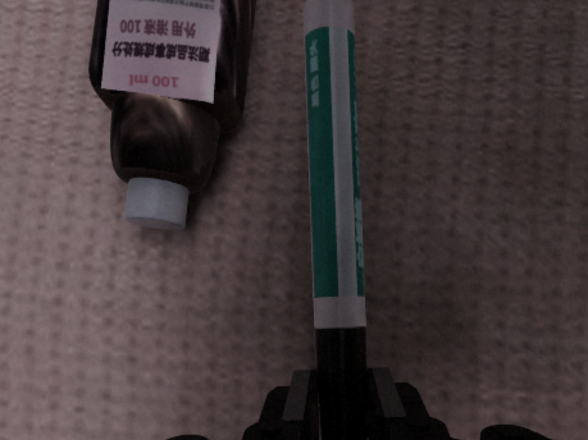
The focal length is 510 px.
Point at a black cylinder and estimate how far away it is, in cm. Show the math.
Position in the image: (333, 380)
Endpoints: (319, 405), (366, 403)
Apparent size = √((366 - 319)² + (405 - 403)²) = 47 px
Physical size ≈ 1.4 cm
Distance from the camera = focal length × physical size / apparent size = 510 × 1.4 / 47 = 15.2 cm
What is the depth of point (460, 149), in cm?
22.6
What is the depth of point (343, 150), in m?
0.15
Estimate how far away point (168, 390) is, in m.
0.22
